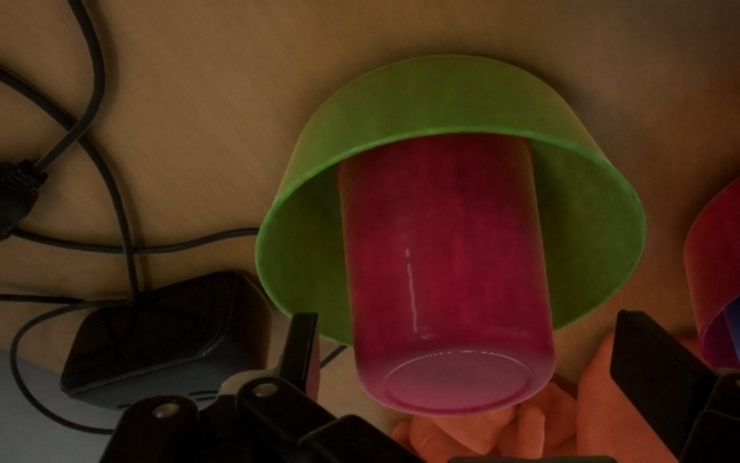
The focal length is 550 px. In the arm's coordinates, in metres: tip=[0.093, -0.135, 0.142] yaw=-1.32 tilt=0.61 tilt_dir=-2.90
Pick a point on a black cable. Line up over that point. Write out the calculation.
Black cable: pixel (21, 197)
Where the gripper would land: (441, 180)
Gap right in the image ≈ -0.153 m
Gap up in the image ≈ 0.002 m
Image right, in the arm's axes = (cos(yaw), sin(yaw)) = (cos(-1.32), sin(-1.32)) = (0.248, -0.969)
Image up, in the arm's axes = (-sin(yaw), cos(yaw)) = (0.969, 0.248)
Move = gap right × image right + gap up × image up = -0.153 × (0.248, -0.969) + 0.002 × (0.969, 0.248) = (-0.036, 0.149) m
Target = tip + move = (0.093, -0.135) + (-0.036, 0.149) = (0.057, 0.014) m
Length of the move = √((-0.036)² + 0.149²) = 0.153 m
Lined up before moving (within 0.02 m)? 0.153 ≥ 0.02, so no
